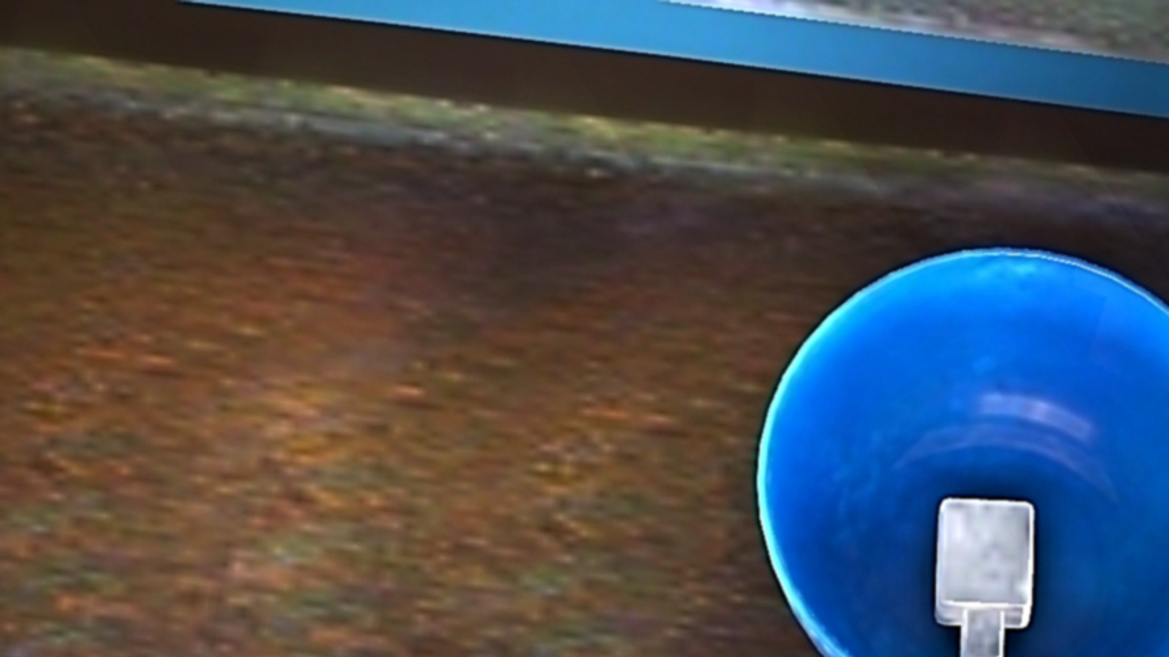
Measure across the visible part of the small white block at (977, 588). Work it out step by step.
Real span ~ 1.7 cm
Opposite edges: (936, 587), (1032, 590)
Span in the image = sqrt((1032 - 936)**2 + (590 - 587)**2) = 96 px
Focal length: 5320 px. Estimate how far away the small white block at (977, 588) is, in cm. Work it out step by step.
Distance = focal length * real span / span in the image = 5320 * 1.7 / 96 = 94.2 cm
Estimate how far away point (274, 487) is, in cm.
98.9
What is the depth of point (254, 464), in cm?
99.0
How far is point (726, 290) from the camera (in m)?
1.001
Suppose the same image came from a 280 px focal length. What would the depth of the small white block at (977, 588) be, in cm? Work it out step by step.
Distance = focal length * real span / span in the image = 280 * 1.7 / 96 = 5.0 cm
